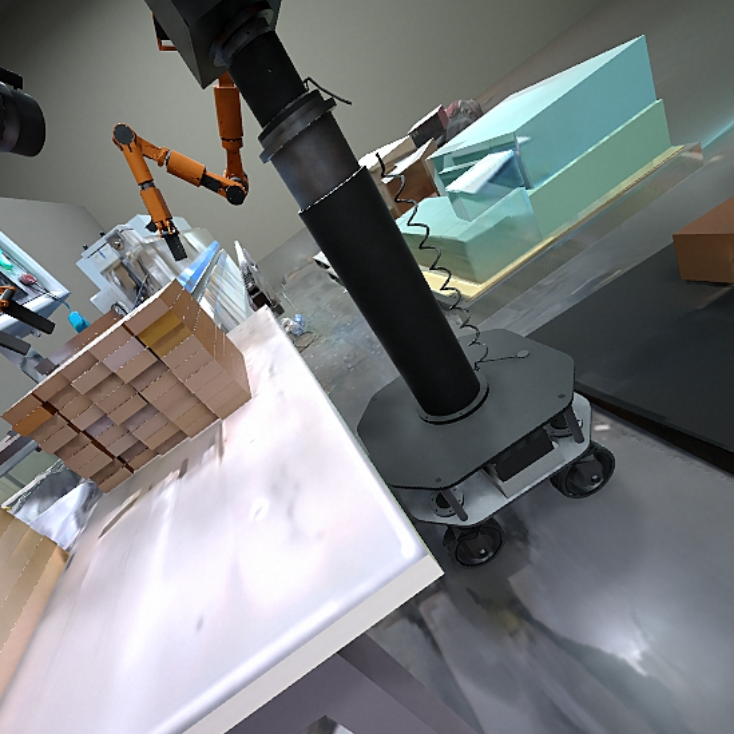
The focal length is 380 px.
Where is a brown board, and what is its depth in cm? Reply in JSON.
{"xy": [82, 338], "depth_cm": 66.8}
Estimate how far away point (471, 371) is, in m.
0.92
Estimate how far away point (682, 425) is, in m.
0.90
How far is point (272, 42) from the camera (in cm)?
61.5
